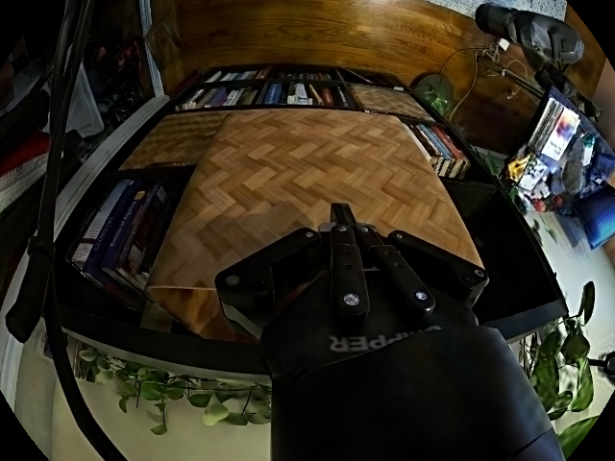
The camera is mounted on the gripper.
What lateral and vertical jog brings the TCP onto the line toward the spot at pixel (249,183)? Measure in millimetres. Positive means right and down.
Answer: [-79, -1]
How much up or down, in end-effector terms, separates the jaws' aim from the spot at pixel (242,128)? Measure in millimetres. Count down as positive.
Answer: -50
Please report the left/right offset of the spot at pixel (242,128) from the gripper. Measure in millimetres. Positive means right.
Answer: -109
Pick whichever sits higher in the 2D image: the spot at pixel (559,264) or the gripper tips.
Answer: the gripper tips
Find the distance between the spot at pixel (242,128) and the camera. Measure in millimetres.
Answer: 315
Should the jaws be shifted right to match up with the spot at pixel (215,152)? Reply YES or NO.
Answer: NO
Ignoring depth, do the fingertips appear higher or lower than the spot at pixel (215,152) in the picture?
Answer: lower
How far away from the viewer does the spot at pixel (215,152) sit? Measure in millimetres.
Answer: 275
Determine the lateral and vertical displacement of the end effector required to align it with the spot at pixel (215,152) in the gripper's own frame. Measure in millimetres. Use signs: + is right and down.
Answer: [-133, -26]
